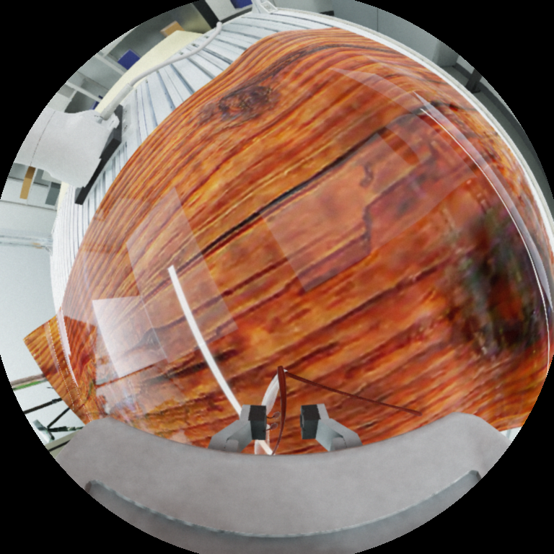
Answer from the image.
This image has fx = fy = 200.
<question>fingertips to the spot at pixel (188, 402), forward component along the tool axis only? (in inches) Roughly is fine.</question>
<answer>The spot at pixel (188, 402) is 3 inches ahead.</answer>
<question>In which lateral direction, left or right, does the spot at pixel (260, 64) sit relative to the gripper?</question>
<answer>The answer is left.</answer>
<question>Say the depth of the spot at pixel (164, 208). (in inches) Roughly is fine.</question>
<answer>It's roughly 7 inches from the lens.</answer>
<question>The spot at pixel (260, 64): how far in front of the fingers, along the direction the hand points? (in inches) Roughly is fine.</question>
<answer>Approx. 2 inches.</answer>
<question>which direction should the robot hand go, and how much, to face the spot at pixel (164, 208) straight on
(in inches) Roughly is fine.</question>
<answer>Correction is 5 inches left and 6 inches up.</answer>
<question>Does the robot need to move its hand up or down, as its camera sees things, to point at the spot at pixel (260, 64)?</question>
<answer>Shift up.</answer>
